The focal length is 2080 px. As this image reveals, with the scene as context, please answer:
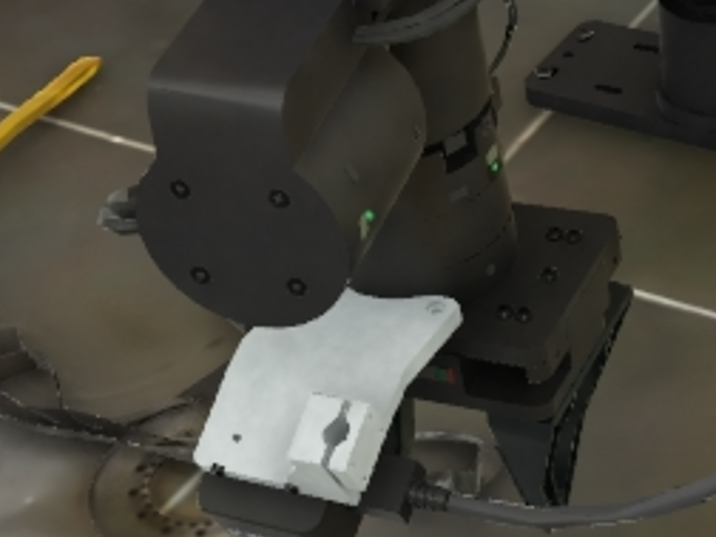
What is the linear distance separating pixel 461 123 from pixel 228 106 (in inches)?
4.17

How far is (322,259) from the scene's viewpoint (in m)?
0.50

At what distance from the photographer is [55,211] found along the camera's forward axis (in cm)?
105.5

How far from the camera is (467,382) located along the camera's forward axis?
60.1 centimetres

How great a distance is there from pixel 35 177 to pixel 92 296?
11.4cm

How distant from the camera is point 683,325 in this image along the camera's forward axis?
3.006 feet

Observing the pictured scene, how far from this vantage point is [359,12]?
1.694ft

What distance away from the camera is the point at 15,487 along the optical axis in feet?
2.94

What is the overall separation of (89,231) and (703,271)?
30.5cm

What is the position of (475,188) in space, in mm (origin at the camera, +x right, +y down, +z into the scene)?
(33, -22, 584)

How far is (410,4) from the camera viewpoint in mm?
544

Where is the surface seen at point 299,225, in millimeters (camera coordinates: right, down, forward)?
(-14, -10, 497)

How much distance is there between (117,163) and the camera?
1081 mm

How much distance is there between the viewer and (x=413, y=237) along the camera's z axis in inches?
22.99

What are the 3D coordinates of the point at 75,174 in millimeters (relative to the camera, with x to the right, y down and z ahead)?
(-147, -49, 1078)
